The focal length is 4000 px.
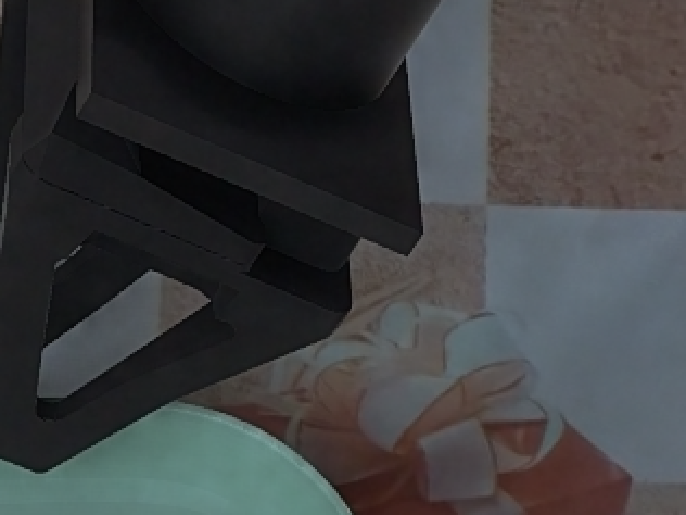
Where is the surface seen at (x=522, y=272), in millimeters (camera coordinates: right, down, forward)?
(37, 3, 829)

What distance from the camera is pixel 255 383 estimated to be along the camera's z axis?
2.668 feet

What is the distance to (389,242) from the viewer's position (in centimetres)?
70.1

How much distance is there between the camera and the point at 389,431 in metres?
0.808

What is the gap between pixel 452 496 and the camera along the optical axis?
0.801m

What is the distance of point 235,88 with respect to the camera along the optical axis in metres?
0.705

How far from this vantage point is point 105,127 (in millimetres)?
684

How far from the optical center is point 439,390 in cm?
81.4

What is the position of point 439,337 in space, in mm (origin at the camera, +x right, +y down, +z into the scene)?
(20, 16, 820)

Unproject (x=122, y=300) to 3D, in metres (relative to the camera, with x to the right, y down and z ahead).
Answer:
(-0.045, 0.009, 0.823)

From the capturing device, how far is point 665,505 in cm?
80.1

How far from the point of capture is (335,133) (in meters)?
0.711
